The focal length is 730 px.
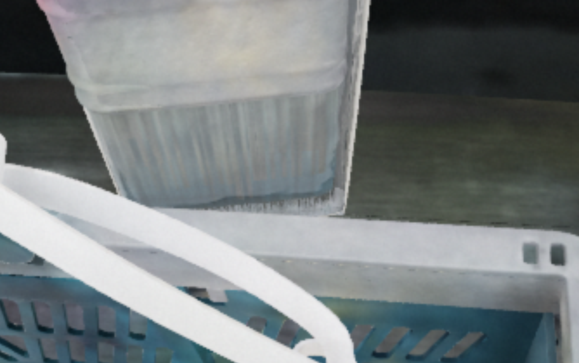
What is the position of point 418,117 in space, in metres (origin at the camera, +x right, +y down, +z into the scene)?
(0.063, -0.031, 0.358)

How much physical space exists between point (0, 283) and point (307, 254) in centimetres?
7.8

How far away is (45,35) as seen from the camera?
0.36 meters

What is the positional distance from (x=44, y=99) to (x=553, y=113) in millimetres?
258

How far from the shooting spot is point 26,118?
381mm

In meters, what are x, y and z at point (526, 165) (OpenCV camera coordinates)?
(0.109, -0.007, 0.335)

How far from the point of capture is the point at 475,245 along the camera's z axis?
0.14m

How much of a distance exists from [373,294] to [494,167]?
0.20m

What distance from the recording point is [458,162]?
1.115 ft

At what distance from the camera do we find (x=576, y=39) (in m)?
0.31

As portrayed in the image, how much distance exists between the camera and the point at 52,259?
6.6cm

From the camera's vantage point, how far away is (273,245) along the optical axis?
0.481ft

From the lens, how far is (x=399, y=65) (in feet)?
1.11

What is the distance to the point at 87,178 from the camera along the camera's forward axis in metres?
0.35

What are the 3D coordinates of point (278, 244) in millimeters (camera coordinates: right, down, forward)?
(-2, 13, 147)
